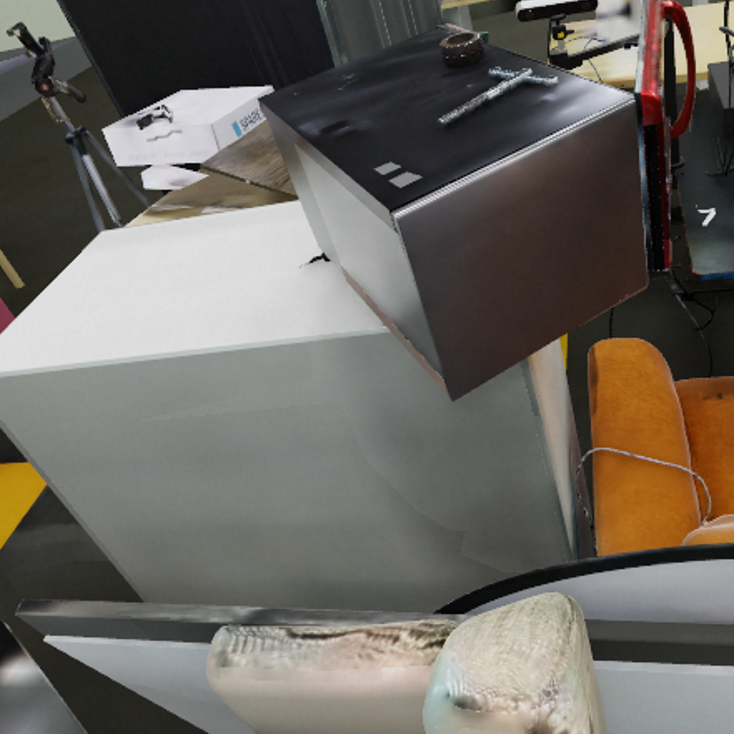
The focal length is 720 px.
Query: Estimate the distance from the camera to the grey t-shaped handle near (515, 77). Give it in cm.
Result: 84 centimetres
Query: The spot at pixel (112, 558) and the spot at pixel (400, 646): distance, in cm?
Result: 91 centimetres
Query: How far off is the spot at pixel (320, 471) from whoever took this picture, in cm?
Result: 127 centimetres
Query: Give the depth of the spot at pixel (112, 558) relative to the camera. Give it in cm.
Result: 157 centimetres
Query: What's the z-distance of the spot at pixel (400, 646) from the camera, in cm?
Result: 84 centimetres
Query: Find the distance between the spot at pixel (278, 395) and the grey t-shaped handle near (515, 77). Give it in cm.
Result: 60 centimetres
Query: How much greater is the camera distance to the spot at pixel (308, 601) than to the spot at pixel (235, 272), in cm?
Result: 26 centimetres
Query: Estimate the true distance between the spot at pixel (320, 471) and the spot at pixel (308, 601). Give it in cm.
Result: 41 centimetres
